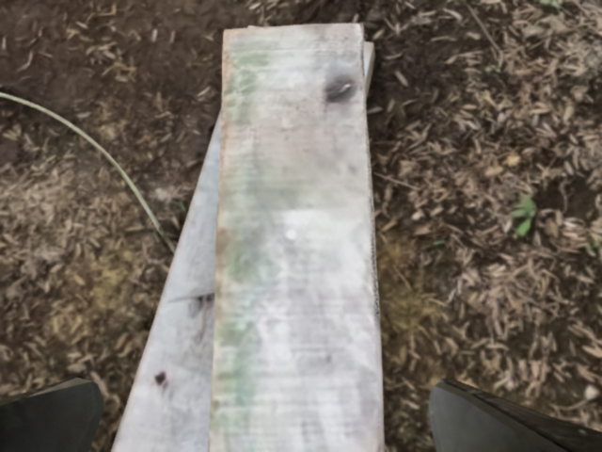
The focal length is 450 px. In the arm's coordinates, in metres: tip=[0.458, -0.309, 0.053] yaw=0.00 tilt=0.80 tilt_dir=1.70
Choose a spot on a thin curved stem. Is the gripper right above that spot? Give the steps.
Thin curved stem: pixel (53, 114)
Spot straight below the gripper: (295, 359)
Error right in the image ≈ -0.156 m
Error up in the image ≈ 0.138 m
Image right, in the arm's axes = (cos(yaw), sin(yaw)) = (cos(0.00), sin(0.00)) = (1.000, 0.000)
Image up, in the arm's axes = (-sin(yaw), cos(yaw)) = (0.000, 1.000)
Move = error right × image right + error up × image up = -0.156 × (1.000, 0.000) + 0.138 × (0.000, 1.000) = (-0.156, 0.138) m
New position = tip + move = (0.458, -0.309) + (-0.156, 0.138) = (0.302, -0.171) m
Distance to move = √((-0.156)² + 0.138²) = 0.208 m
Lined up (within 0.02 m)? 0.208 ≥ 0.02, so no
